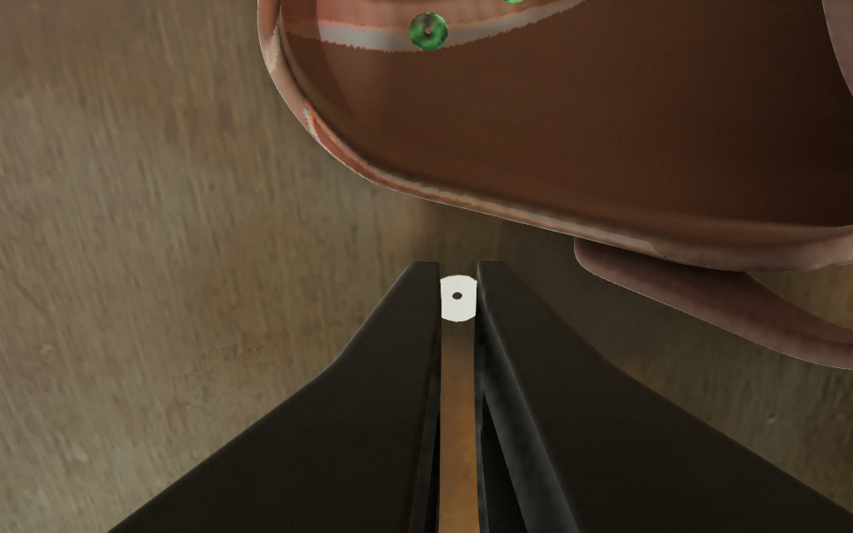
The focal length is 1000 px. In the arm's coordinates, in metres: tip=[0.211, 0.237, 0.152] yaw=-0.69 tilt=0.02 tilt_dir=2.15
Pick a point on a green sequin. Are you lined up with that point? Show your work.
Green sequin: at (436, 36)
Where the gripper would land: (455, 86)
Error right in the image ≈ -0.003 m
Error up in the image ≈ 0.008 m
Image right, in the arm's axes = (cos(yaw), sin(yaw)) = (cos(-0.69), sin(-0.69)) = (0.771, -0.637)
Image up, in the arm's axes = (-sin(yaw), cos(yaw)) = (0.637, 0.771)
Move = error right * image right + error up * image up = -0.003 * (0.771, -0.637) + 0.008 * (0.637, 0.771) = (0.003, 0.008) m
Target = tip + move = (0.211, 0.237) + (0.003, 0.008) = (0.214, 0.245) m
Length of the move = sqrt(0.003^2 + 0.008^2) = 0.009 m
Lined up (within 0.02 m)? 0.009 < 0.02, so yes
